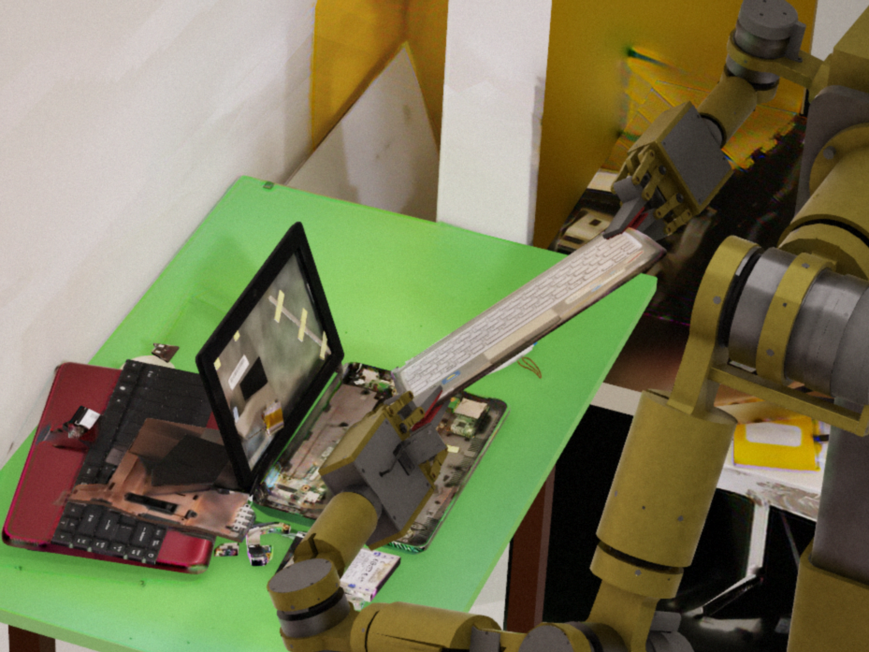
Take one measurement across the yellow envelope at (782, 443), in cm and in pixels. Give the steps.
Actual size ≈ 9.6 cm
Endpoints: (733, 443), (813, 443)
Size in the image = 813 - 733 = 80 px
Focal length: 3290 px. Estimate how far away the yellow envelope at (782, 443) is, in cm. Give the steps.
Distance from the camera = focal length × actual size / size in the image = 3290 × 9.6 / 80 = 394.8 cm
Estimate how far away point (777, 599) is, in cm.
386.9
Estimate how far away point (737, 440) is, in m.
3.88
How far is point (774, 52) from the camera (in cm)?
353.2
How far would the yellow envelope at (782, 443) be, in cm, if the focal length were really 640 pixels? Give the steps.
Distance from the camera = focal length × actual size / size in the image = 640 × 9.6 / 80 = 76.8 cm
